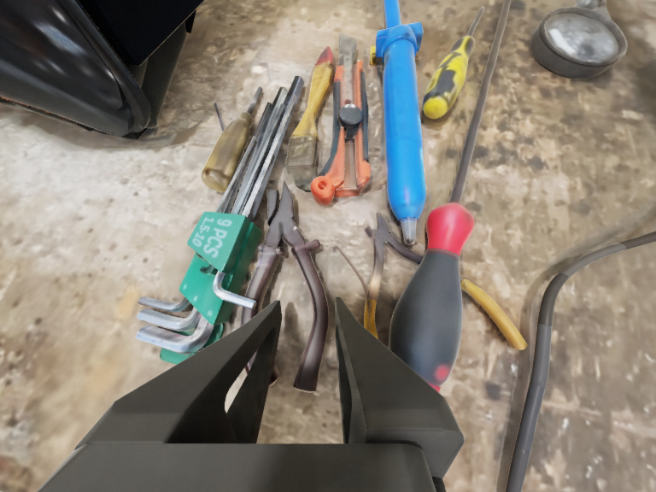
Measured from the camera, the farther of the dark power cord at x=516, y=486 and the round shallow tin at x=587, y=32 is the round shallow tin.
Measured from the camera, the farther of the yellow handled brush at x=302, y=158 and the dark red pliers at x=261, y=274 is the yellow handled brush.
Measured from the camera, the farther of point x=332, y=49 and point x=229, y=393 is point x=332, y=49.
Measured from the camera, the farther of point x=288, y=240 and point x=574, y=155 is point x=574, y=155.
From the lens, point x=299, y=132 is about 15.9 centimeters away.
